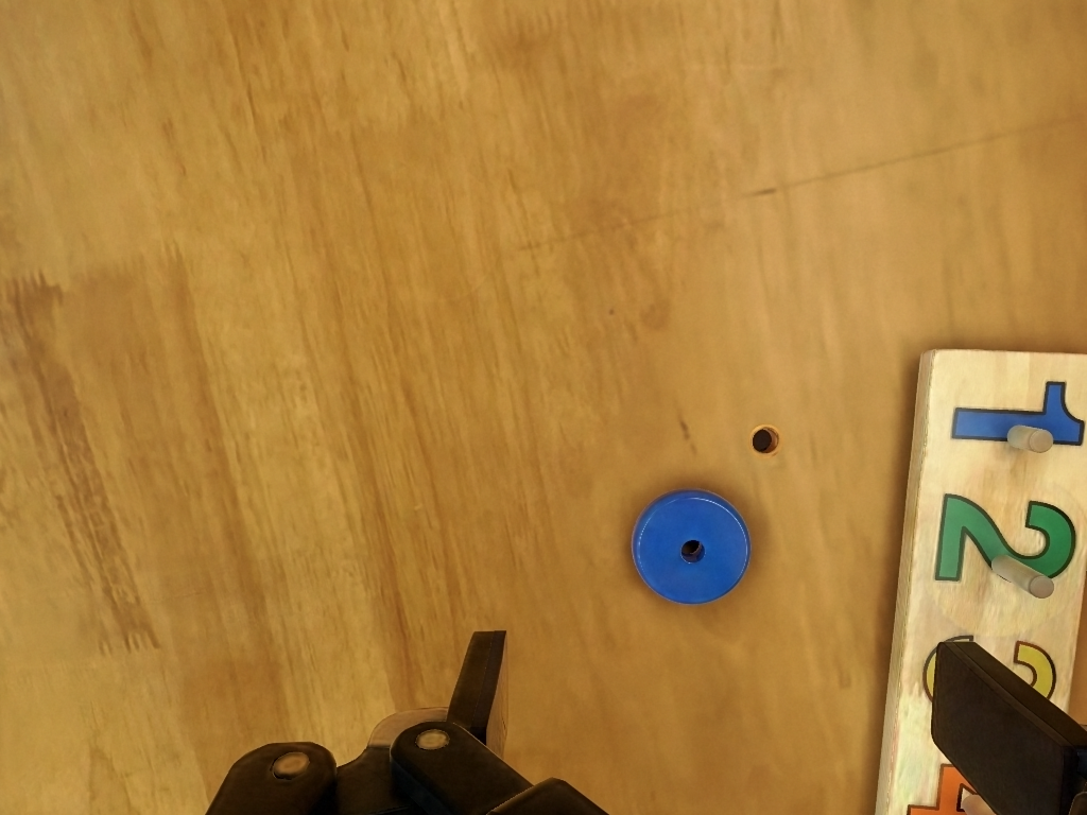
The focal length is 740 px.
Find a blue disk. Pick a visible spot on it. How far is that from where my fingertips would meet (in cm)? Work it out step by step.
Where the fingertips would meet: pixel (706, 654), depth: about 16.3 cm
Blue disk: pixel (726, 531), depth: about 23.8 cm
Forward = object depth - fingertip depth = 23.8 - 16.3 = 7.5 cm
Right of the fingertips: about 2.3 cm
Down from the fingertips: about -1.5 cm
Distance = sqrt(forward^2 + right^2 + down^2) = sqrt(7.5^2 + 2.3^2 + (-1.5)^2) = 8.0 cm
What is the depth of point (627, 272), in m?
0.242
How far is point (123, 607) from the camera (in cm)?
26.4
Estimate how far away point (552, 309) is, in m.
0.244
